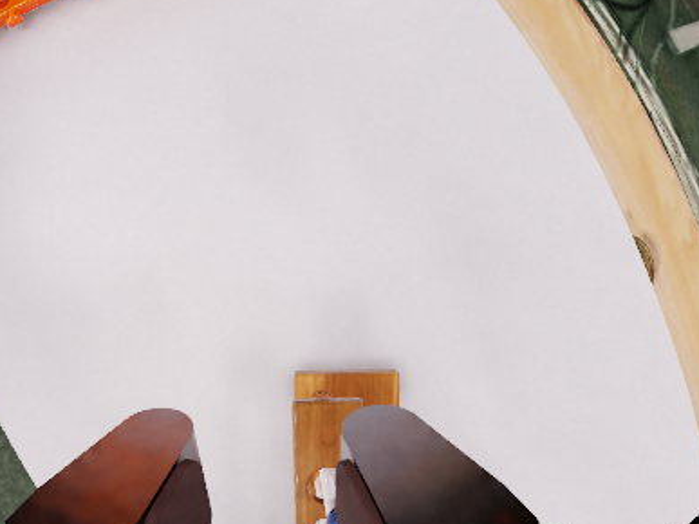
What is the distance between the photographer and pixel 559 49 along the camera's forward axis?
355mm

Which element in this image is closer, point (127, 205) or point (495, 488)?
point (495, 488)

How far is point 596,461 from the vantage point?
326mm

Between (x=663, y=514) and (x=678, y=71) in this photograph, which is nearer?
(x=663, y=514)

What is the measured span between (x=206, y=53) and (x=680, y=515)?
55.8 cm

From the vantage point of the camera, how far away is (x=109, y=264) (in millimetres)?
295

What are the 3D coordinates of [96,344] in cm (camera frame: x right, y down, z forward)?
(-17.0, 5.5, 29.2)

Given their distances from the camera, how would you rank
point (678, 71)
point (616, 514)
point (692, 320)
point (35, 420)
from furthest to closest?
1. point (678, 71)
2. point (692, 320)
3. point (616, 514)
4. point (35, 420)

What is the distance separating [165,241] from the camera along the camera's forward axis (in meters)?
0.30

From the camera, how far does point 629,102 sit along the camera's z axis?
361mm

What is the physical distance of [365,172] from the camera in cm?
31.5

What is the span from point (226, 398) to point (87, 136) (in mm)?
207

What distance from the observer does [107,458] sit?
0.10m

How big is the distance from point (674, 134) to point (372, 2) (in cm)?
101.5

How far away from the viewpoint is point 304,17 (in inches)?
12.43

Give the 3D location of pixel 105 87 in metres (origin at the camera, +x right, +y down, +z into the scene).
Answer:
(-0.171, -0.128, 0.299)

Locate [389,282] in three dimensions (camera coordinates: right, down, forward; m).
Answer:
(0.026, 0.013, 0.314)

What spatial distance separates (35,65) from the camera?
0.964 feet

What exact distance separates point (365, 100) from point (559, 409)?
25.9cm

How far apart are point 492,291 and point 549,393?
3.48 inches

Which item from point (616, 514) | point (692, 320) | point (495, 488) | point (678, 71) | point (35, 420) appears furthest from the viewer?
point (678, 71)

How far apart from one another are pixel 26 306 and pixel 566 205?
39.6 centimetres

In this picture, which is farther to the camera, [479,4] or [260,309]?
[479,4]
